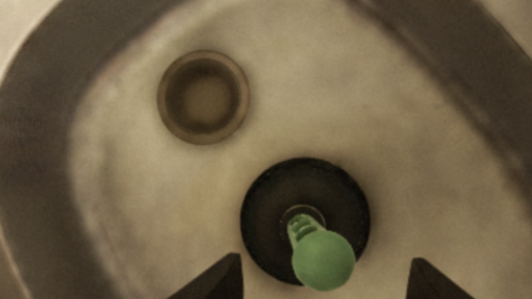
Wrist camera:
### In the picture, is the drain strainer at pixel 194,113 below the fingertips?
no

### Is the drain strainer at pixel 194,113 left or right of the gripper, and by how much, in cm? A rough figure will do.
10 to the left

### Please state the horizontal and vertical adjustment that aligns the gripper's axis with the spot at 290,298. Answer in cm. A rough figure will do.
3 to the left and 16 down

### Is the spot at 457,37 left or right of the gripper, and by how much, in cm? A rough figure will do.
8 to the right

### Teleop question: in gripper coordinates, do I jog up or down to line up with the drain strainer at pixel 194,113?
down

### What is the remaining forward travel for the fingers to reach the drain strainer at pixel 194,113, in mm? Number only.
217

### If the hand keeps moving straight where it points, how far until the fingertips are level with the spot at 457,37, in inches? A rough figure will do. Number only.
8

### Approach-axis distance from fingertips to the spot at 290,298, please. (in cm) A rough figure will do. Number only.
15

